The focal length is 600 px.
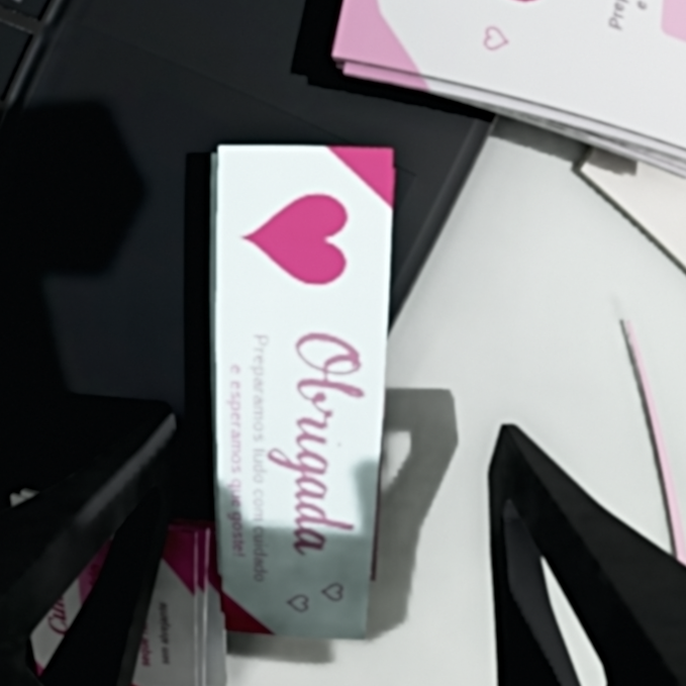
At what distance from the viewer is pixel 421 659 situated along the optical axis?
14.6 centimetres

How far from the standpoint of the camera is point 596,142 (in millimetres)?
98

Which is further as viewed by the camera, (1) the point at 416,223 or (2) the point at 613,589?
(1) the point at 416,223

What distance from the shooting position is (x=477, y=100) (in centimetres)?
9.1

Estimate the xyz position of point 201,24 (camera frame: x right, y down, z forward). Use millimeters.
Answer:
(-27, -61, 102)

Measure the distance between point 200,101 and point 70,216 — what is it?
1.38 inches

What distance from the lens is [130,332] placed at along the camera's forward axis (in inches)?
4.52

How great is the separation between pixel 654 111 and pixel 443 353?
0.065 m

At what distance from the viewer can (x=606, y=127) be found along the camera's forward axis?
0.091 m

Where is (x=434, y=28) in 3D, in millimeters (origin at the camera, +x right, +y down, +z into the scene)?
(15, -49, 86)

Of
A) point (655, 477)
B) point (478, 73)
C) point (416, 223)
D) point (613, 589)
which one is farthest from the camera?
point (655, 477)

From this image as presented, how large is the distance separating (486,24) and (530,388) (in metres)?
0.077

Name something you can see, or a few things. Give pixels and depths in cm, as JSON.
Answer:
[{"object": "long pink paper strip", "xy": [679, 534], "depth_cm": 13.4}]

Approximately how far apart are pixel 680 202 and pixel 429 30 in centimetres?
7.1

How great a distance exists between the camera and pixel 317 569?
3.94 inches

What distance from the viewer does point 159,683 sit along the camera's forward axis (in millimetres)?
129

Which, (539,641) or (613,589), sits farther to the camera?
(539,641)

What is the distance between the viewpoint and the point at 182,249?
11.1cm
